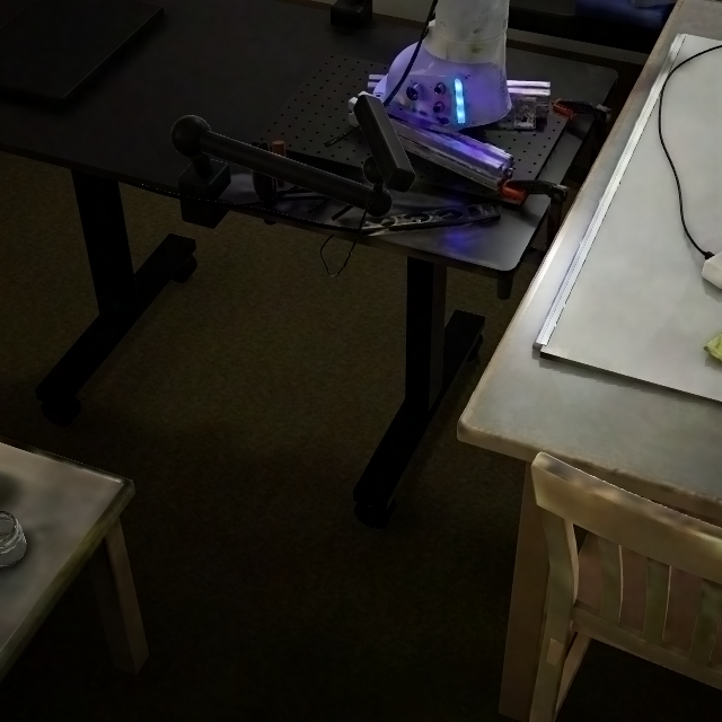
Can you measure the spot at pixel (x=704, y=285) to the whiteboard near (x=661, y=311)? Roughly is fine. I'd say 0.1 m.
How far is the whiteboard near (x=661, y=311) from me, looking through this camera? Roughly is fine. The whiteboard near (x=661, y=311) sits about 1.8 m away.
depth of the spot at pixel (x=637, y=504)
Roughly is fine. Close to 1.3 m.
